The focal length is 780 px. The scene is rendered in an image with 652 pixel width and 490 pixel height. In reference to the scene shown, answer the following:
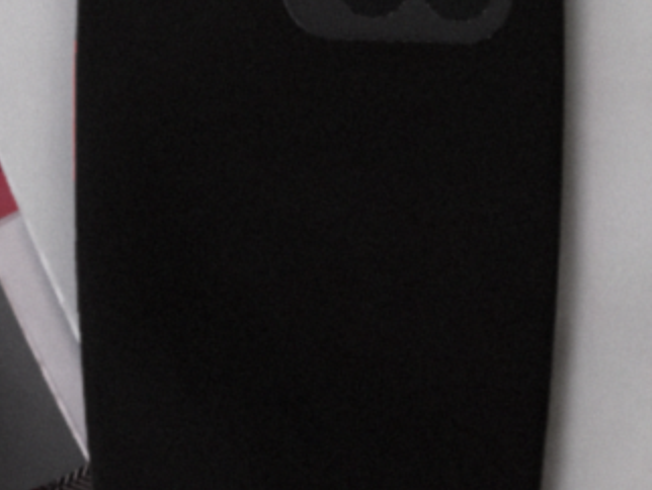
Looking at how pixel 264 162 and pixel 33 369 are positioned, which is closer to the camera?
pixel 264 162

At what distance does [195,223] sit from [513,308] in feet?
0.170

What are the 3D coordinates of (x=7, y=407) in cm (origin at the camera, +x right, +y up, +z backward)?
(-36.9, -18.2, -83.3)

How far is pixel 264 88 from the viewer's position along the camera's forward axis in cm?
11.8

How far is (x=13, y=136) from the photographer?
0.129m

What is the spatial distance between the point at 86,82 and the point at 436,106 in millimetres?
55

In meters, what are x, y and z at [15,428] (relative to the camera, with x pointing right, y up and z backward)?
(-0.362, -0.206, -0.835)

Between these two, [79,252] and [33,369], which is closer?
[79,252]

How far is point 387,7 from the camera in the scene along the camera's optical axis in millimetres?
117

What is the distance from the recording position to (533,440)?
12.4 cm

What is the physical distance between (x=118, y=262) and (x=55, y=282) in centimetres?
1.9

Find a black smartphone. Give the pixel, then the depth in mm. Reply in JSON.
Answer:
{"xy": [239, 160], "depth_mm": 119}

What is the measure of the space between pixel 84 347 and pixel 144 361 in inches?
0.42

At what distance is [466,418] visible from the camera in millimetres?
123

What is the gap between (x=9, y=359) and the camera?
2.716ft

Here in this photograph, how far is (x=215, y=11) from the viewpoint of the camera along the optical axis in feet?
0.384

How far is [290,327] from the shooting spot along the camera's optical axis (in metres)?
0.122
